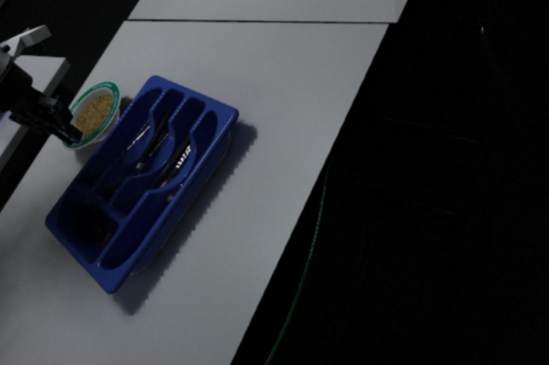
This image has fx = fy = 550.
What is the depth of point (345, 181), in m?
0.831
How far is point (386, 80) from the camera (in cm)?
143.5
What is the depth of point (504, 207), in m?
1.379
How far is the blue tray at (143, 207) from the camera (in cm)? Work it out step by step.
Physical size: about 34.7 cm
Opposite edges: (80, 264), (204, 95)
Size in the image = sqrt((204 - 80)^2 + (264 - 95)^2) = 210 px
Depth = focal length * physical size / size in the image = 550 * 34.7 / 210 = 90.9 cm
